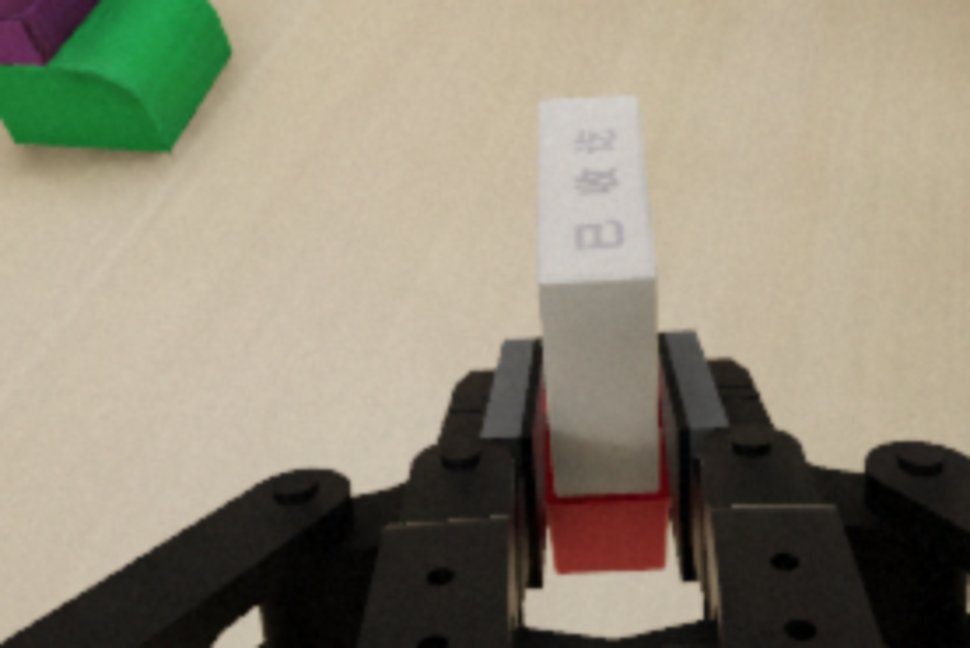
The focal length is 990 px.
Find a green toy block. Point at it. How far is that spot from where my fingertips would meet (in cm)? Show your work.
Where the fingertips would meet: at (603, 409), depth ≈ 15.5 cm
Green toy block: at (152, 29), depth ≈ 36.2 cm
Ahead = object depth - fingertip depth = 36.2 - 15.5 = 20.7 cm
Right of the fingertips ≈ -16.1 cm
Down from the fingertips ≈ -9.9 cm
Straight-line distance = √(ahead² + right² + down²) = √(20.7² + (-16.1)² + (-9.9)²) = 28.0 cm
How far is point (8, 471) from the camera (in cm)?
27.3
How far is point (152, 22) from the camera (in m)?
0.36
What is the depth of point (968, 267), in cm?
30.6
